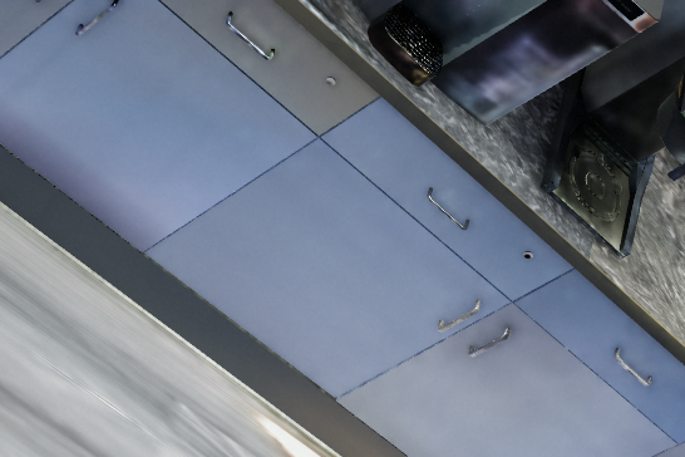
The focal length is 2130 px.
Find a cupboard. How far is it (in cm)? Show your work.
Pixel: (92, 75)
Endpoints: (31, 31), (225, 197)
Apparent size = √((225 - 31)² + (197 - 31)²) = 255 px
True size ≈ 45.3 cm
Distance = focal length · true size / apparent size = 2130 · 45.3 / 255 = 378.4 cm
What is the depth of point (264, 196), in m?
3.900
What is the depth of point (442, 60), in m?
3.685
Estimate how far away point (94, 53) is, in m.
3.679
